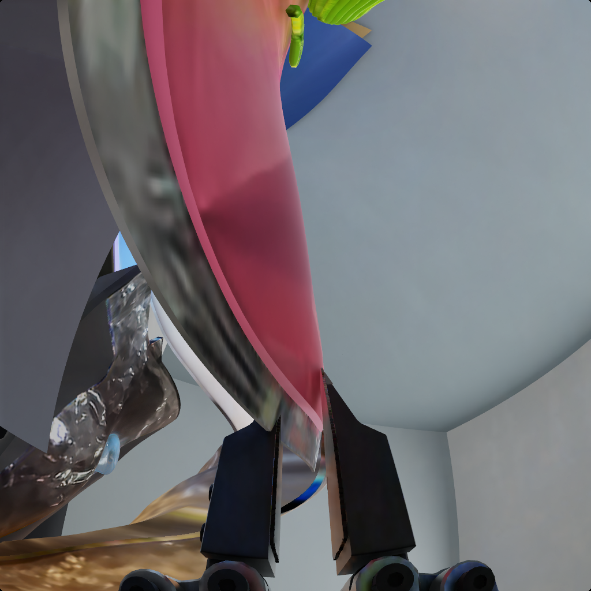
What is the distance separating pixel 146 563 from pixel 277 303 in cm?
19.7

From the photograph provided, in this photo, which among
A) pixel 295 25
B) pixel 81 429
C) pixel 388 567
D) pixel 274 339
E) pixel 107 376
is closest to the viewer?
pixel 388 567

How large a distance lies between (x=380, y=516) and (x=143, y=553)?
0.609 ft

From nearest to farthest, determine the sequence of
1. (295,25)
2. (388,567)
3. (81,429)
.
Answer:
(388,567) < (295,25) < (81,429)

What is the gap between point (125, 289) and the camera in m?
0.17

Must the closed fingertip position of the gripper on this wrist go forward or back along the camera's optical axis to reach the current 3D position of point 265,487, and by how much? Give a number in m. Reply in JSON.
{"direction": "back", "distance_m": 0.048}

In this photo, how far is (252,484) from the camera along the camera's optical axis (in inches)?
1.73

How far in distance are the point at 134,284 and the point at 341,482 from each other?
18.3cm

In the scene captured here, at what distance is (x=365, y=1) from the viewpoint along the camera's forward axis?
0.284 ft

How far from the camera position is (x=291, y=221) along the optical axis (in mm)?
81

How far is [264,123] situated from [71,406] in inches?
8.83

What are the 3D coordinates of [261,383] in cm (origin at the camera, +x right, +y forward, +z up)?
(-0.7, 5.6, -1.8)

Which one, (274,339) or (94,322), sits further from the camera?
(94,322)

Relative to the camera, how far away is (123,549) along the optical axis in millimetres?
109

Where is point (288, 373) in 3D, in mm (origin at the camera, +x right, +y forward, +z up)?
(-2, 65, -18)

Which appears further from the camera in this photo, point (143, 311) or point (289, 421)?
point (143, 311)

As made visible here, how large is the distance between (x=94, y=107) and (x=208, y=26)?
0.091ft

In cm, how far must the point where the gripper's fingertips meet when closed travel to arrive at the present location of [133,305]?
16.1

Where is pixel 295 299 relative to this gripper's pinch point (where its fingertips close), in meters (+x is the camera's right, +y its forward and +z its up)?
(-0.002, -0.015, 0.023)

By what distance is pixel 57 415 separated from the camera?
144 mm

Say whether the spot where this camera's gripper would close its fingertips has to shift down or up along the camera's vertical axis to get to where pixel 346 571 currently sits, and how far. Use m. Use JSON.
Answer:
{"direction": "down", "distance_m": 0.030}

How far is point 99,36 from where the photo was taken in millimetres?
11

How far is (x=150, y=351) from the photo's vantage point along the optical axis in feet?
0.79

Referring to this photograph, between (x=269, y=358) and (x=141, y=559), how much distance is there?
0.620ft

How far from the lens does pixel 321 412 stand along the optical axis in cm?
8.7

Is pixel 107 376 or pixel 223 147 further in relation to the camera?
pixel 107 376

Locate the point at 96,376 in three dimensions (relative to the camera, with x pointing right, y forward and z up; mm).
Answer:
(-157, 182, -64)
